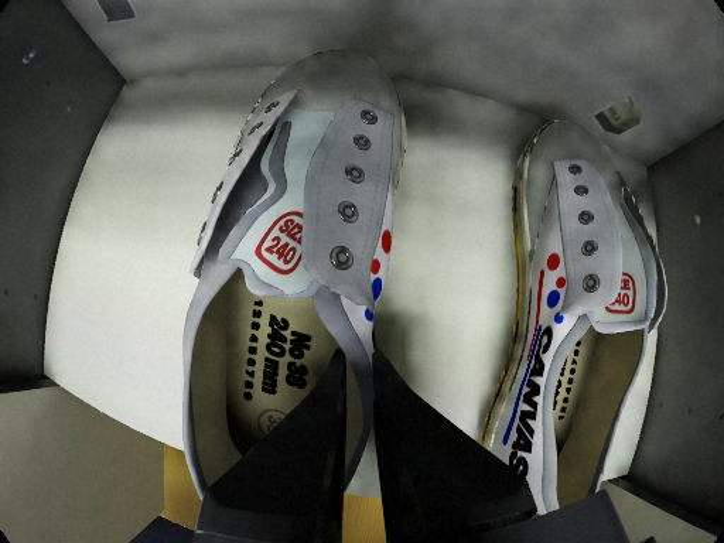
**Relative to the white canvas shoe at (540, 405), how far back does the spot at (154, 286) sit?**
5.6 cm

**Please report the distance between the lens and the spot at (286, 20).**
14.7 cm

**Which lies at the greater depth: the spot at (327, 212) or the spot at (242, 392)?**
The spot at (242, 392)

